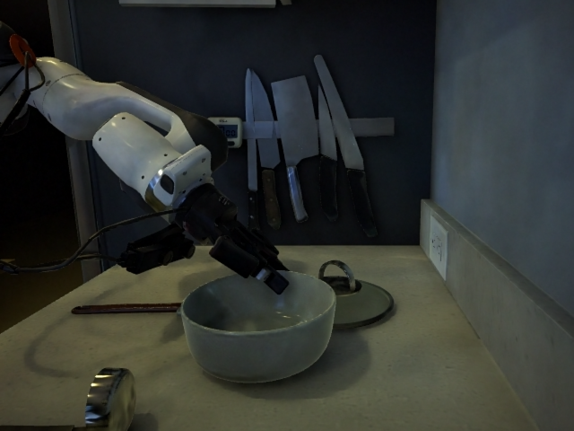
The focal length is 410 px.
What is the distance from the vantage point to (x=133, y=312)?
1.976 ft

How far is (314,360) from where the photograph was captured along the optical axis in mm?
434

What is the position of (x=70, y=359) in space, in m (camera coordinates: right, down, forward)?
(-0.257, 0.171, 0.485)

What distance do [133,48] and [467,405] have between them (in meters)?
0.902

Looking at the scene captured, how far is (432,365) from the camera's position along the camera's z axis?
0.445 m

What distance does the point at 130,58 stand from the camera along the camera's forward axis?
901 millimetres

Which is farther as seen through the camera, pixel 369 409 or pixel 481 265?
pixel 481 265

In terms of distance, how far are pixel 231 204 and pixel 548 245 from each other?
1.211ft

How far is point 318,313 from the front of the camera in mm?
516

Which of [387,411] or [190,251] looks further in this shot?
[190,251]

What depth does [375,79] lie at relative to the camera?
83.1cm

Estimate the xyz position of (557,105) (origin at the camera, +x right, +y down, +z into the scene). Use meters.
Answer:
(0.230, -0.093, 0.348)

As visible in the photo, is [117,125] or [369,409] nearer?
[369,409]

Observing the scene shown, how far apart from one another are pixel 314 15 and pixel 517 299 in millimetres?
670

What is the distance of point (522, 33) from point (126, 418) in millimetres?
526

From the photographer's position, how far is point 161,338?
1.733ft

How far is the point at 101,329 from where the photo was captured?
1.836ft
